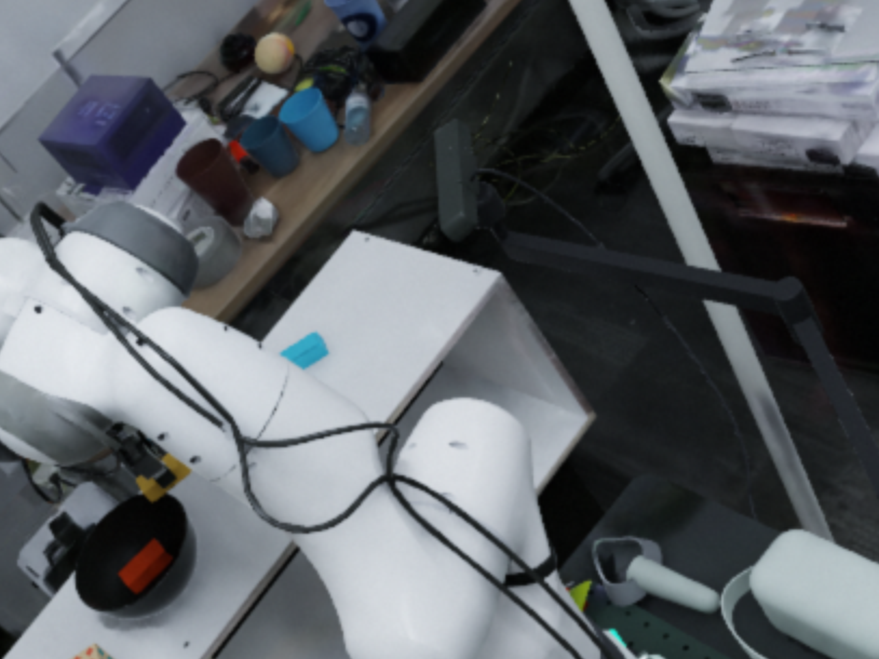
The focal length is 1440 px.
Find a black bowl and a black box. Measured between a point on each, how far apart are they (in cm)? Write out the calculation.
Black bowl: at (119, 528), depth ≈ 185.2 cm
Black box: at (428, 18), depth ≈ 229.9 cm
Difference in the image plane ≈ 88.9 cm
Depth difference = 229.9 − 185.2 = 44.7 cm
Straight-line distance = √(difference in the image plane² + depth difference²) = √(88.9² + 44.7²) = 99.5 cm
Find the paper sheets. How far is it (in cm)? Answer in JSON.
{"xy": [843, 44], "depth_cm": 196.6}
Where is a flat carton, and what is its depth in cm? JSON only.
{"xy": [856, 93], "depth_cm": 191.6}
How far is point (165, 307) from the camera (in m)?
1.12
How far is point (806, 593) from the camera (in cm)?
126.8
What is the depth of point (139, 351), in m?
1.04
